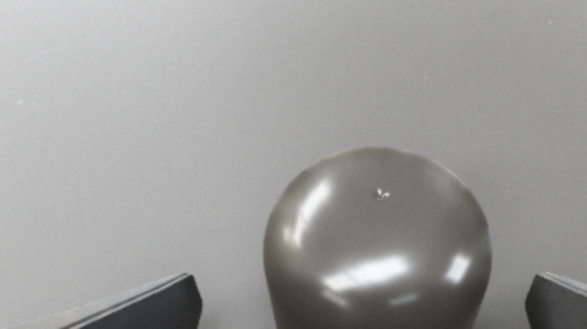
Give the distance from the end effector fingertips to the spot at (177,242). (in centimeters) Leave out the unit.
7.5
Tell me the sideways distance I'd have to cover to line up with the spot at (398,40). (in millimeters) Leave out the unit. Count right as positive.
+18
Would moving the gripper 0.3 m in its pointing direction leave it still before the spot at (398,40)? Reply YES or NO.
NO
